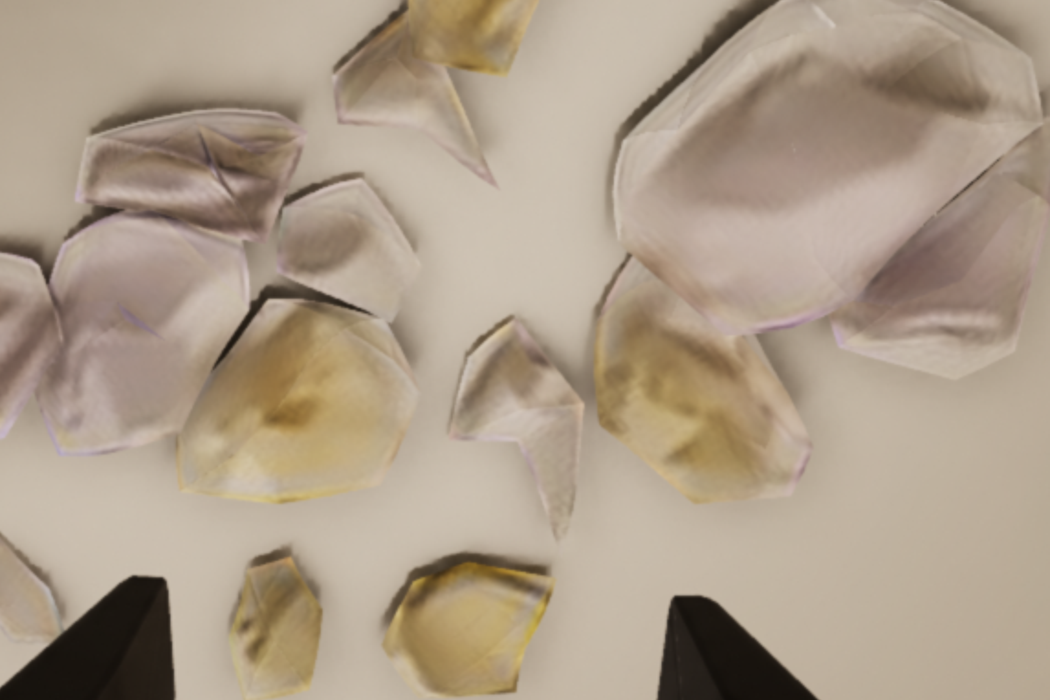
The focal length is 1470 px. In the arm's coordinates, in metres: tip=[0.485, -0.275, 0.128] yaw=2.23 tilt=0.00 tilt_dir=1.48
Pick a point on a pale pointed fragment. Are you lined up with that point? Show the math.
Pale pointed fragment: at (411, 98)
Where the gripper would land: (426, 116)
Offset right in the picture ≈ -0.002 m
Offset up in the picture ≈ 0.004 m
Picture right, in the arm's axes = (cos(yaw), sin(yaw)) = (cos(2.23), sin(2.23)) = (-0.612, 0.790)
Picture up, in the arm's axes = (-sin(yaw), cos(yaw)) = (-0.790, -0.612)
Move = offset right · picture right + offset up · picture up = -0.002 · (-0.612, 0.790) + 0.004 · (-0.790, -0.612) = (-0.002, -0.004) m
Goal = tip + move = (0.485, -0.275) + (-0.002, -0.004) = (0.483, -0.279) m
Length of the move = √((-0.002)² + (-0.004)²) = 0.004 m
Lined up (within 0.02 m)? 0.004 < 0.02, so yes
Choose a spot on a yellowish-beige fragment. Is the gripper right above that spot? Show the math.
Yellowish-beige fragment: at (347, 418)
Where the gripper would land: (426, 116)
Offset right in the picture ≈ -0.010 m
Offset up in the picture ≈ -0.047 m
Picture right, in the arm's axes = (cos(yaw), sin(yaw)) = (cos(2.23), sin(2.23)) = (-0.612, 0.790)
Picture up, in the arm's axes = (-sin(yaw), cos(yaw)) = (-0.790, -0.612)
Move = offset right · picture right + offset up · picture up = -0.010 · (-0.612, 0.790) + (-0.047) · (-0.790, -0.612) = (0.043, 0.021) m
Goal = tip + move = (0.485, -0.275) + (0.043, 0.021) = (0.528, -0.254) m
Length of the move = √(0.043² + 0.021²) = 0.048 m
Lined up (within 0.02 m)? 0.048 ≥ 0.02, so no
